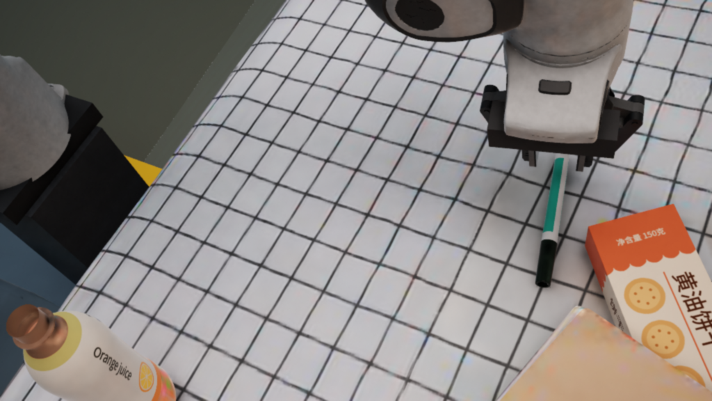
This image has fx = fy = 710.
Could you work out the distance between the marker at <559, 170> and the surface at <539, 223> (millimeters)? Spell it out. Fifty-eight millimetres.
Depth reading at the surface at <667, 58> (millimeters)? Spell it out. Seven hundred sixty-two millimetres.
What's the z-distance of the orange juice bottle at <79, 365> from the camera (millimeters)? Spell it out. Five hundred twenty-two millimetres.
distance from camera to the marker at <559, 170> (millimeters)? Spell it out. Six hundred ninety-eight millimetres.
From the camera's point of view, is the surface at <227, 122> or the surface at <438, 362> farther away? The surface at <227, 122>.
